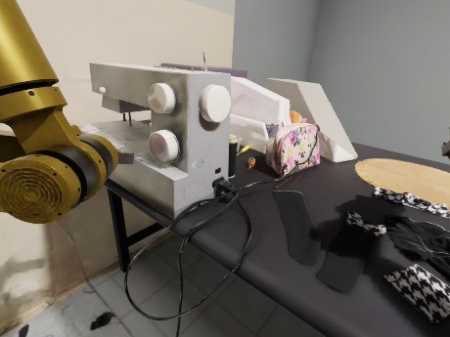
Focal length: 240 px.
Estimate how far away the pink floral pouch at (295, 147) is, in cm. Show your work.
Actual size ≈ 15.0 cm
Endpoints: (295, 123), (295, 172)
Apparent size = 172 − 123 = 49 px
Distance = focal length × actual size ÷ apparent size = 240 × 15.0 ÷ 49 = 73.5 cm
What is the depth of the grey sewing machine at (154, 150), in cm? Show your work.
Actual size ≈ 29.1 cm
Endpoints: (154, 65), (154, 208)
Apparent size = 208 − 65 = 143 px
Distance = focal length × actual size ÷ apparent size = 240 × 29.1 ÷ 143 = 48.8 cm
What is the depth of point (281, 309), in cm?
117.4
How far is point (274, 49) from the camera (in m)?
1.973
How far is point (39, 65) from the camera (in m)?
0.264
